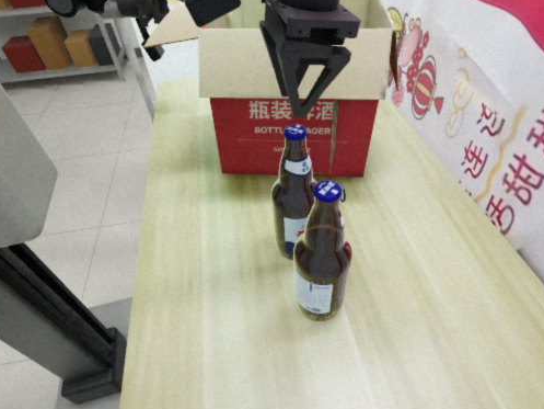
The spot at (107, 229) is at a depth of 163 cm.
From the spot at (16, 407) to the spot at (319, 298) it is 124 cm.
Between the spot at (16, 407) and the spot at (471, 203), the one lying at greater depth is the spot at (16, 407).
From the look of it, the spot at (155, 372) is 43 cm from the camera.
In this image, the depth of the spot at (145, 145) is roughly 210 cm.
From the lens, the spot at (517, 402) is about 38 cm away.
The distance between the lens and the spot at (319, 298) is 42 cm.
Taking depth into account, the spot at (107, 229) and the spot at (517, 402) are 164 cm apart.
